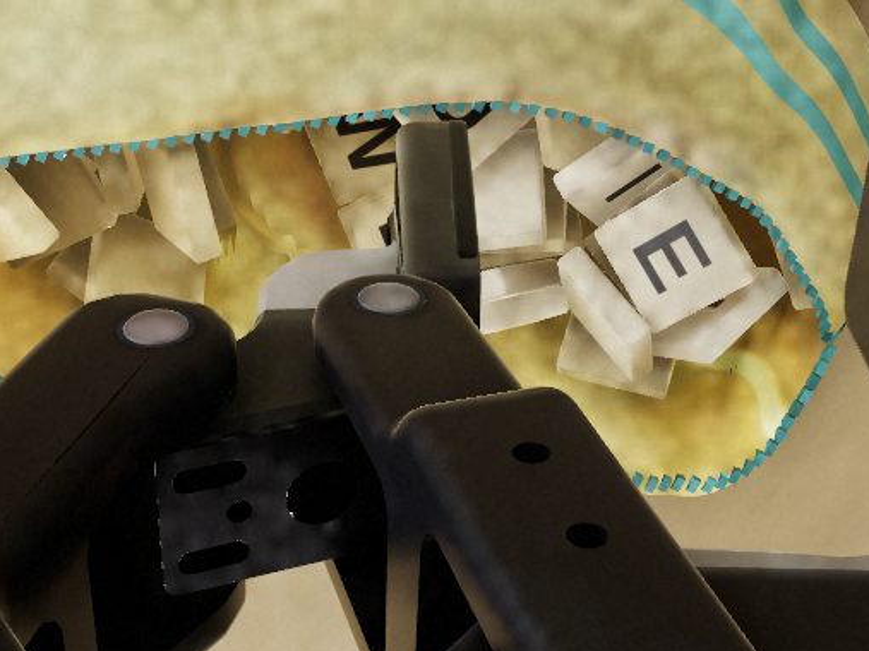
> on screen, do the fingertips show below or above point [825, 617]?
In the picture, the fingertips are above point [825, 617].
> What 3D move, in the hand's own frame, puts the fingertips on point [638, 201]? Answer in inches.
In the end effector's own frame, reaching point [638, 201] takes a move of 0.4 inches right, 1.3 inches down and 2.6 inches forward.
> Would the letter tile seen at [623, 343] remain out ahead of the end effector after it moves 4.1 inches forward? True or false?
false
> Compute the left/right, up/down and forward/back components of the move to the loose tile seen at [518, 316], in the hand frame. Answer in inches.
0.3 inches left, 2.0 inches down and 2.4 inches forward in the gripper frame.
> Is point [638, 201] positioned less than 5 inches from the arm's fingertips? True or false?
true
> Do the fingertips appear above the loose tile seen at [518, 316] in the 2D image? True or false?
True.
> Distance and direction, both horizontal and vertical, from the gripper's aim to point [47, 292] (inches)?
Shift 3.3 inches left and 1.8 inches down.
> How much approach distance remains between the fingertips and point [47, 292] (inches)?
2.6 inches from the fingertips.
